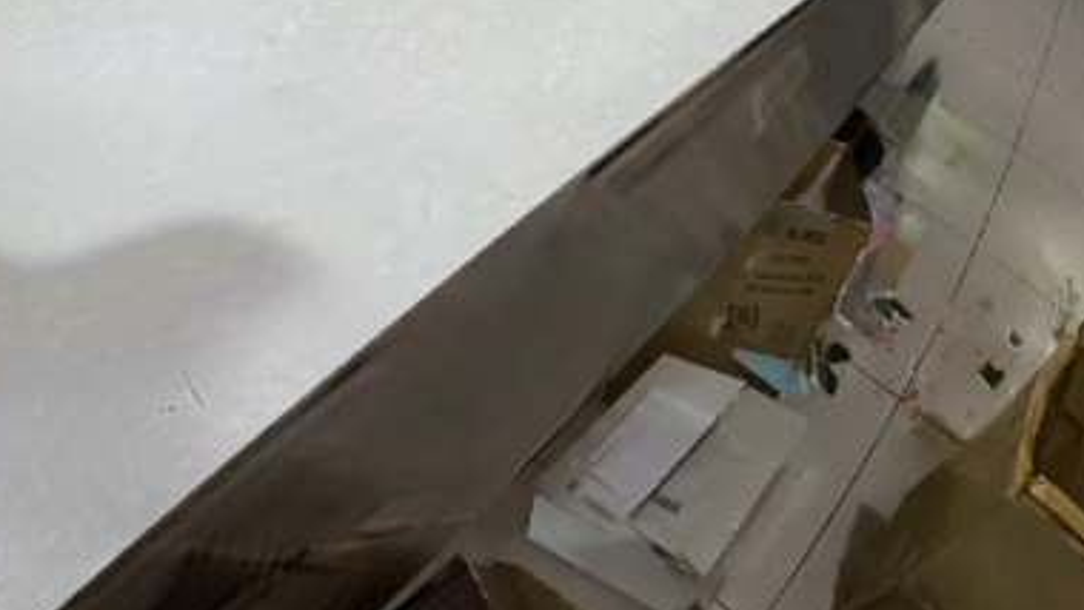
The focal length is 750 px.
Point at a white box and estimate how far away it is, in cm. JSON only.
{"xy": [697, 431], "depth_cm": 89.4}
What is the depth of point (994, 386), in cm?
115.9
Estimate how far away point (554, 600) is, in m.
0.305
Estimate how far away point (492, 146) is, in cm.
20.8
